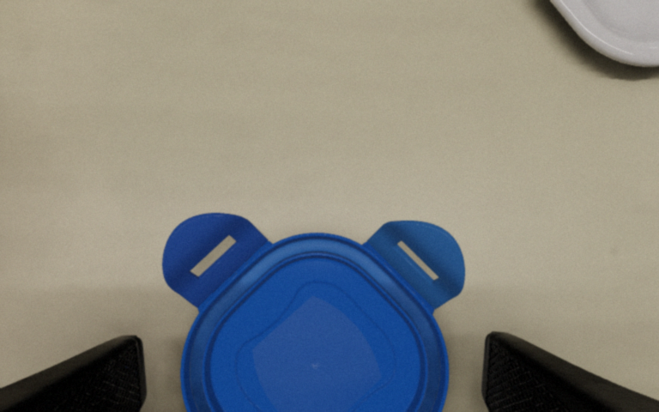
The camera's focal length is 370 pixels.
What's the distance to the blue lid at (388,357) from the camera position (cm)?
12.7 cm.
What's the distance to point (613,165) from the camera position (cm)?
14.6 cm.
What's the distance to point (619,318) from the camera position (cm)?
13.5 cm.
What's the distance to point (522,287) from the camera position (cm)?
13.6 cm.
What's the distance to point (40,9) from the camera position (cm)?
15.6 cm.
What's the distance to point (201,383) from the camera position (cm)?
12.3 cm.
